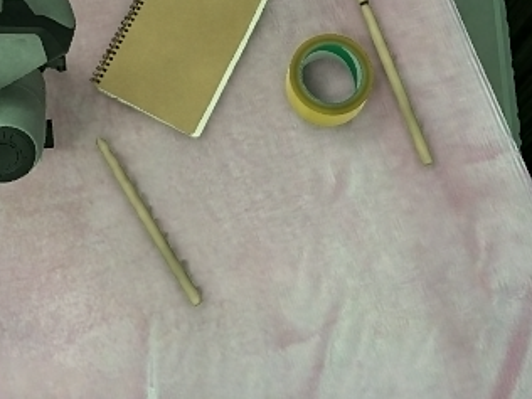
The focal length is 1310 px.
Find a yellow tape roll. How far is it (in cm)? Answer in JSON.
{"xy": [342, 113], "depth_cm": 157.3}
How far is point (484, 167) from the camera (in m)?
1.598
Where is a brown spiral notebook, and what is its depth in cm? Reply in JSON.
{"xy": [174, 32], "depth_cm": 164.7}
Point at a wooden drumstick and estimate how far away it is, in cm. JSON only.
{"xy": [162, 246], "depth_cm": 154.9}
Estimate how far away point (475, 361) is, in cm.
151.6
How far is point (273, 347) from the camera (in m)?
1.523
